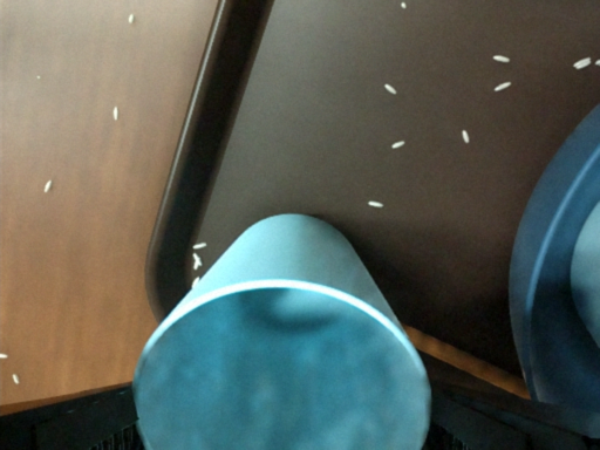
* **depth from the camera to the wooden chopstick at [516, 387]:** 19.8 cm
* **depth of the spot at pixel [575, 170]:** 12.5 cm
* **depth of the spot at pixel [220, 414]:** 14.0 cm
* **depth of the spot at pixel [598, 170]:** 17.0 cm
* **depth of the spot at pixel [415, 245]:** 18.4 cm
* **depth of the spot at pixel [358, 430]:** 13.4 cm
